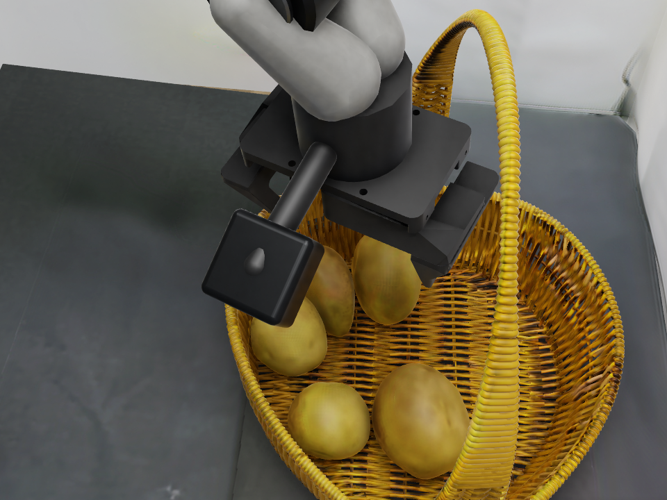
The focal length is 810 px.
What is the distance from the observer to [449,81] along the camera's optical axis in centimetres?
47.4

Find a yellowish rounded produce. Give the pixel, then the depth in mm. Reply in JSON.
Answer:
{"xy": [333, 435], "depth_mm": 492}

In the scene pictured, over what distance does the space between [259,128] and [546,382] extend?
11.12 inches

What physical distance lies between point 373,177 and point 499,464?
145mm

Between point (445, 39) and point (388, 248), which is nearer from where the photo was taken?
point (445, 39)

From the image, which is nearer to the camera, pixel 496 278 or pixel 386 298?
pixel 386 298

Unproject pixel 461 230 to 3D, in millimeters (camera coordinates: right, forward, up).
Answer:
(62, 394, 9)

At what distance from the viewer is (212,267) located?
36.3 cm

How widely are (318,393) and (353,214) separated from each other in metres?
0.148

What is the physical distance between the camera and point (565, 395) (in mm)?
544

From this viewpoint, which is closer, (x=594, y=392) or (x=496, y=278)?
(x=594, y=392)

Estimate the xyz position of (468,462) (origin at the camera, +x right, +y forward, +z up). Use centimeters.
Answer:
(5.4, 32.7, -8.6)

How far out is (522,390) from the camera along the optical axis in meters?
0.556

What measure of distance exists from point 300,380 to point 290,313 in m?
0.203

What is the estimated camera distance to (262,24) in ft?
1.038

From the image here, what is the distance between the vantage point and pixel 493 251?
1.943 ft

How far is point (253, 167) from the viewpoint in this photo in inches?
17.29

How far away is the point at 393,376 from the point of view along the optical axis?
514mm

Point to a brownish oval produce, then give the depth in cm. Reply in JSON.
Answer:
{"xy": [426, 430], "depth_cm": 48.6}

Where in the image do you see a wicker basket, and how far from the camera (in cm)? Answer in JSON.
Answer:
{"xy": [549, 462], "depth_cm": 49.0}
